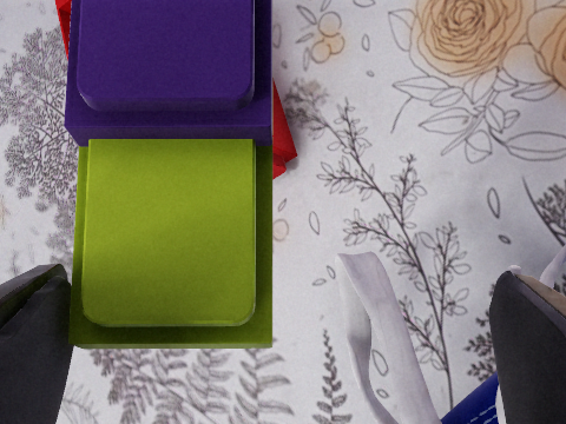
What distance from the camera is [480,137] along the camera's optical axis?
0.857ft

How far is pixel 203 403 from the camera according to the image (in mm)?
307

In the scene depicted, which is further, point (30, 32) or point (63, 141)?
point (30, 32)

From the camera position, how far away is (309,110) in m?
0.301

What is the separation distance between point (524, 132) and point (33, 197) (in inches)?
8.65

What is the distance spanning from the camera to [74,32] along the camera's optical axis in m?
0.139

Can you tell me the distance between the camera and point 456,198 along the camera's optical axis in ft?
0.861

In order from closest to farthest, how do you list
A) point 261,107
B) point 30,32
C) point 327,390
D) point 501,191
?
point 261,107 < point 501,191 < point 327,390 < point 30,32

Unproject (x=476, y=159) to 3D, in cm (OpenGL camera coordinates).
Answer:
(5.8, 1.6, -26.1)

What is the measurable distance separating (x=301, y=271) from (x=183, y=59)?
0.166 metres

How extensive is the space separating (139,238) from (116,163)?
1.3cm

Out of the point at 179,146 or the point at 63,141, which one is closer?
the point at 179,146

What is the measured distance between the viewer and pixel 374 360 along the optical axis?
27.0cm

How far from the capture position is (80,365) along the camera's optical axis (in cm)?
34.7

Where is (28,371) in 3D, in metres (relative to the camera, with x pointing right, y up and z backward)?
(-0.036, -0.023, -0.125)

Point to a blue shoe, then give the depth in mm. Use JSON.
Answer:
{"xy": [361, 307], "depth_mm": 244}

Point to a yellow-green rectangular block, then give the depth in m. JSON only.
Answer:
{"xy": [156, 285], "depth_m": 0.135}

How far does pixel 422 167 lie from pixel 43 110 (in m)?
0.192

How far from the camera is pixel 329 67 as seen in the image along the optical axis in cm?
29.9
